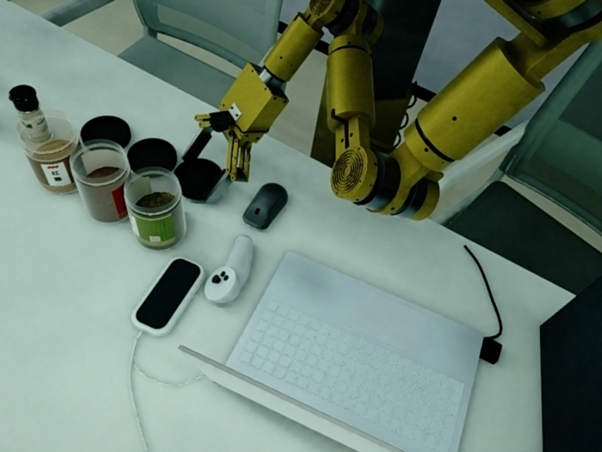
How far does the camera sit from the rounded rectangular gadget located at [161, 321]? Measure in cm. The camera depth at the rounded rectangular gadget located at [161, 321] is 77.1 cm.
How far does the camera sit from the white gadget located at [230, 284]? Measure in cm. The camera depth at the white gadget located at [230, 284] is 77.5 cm.
How far does the camera sit from the laptop located at [389, 396]? Measure in cm. The camera depth at the laptop located at [389, 396] is 74.1 cm.
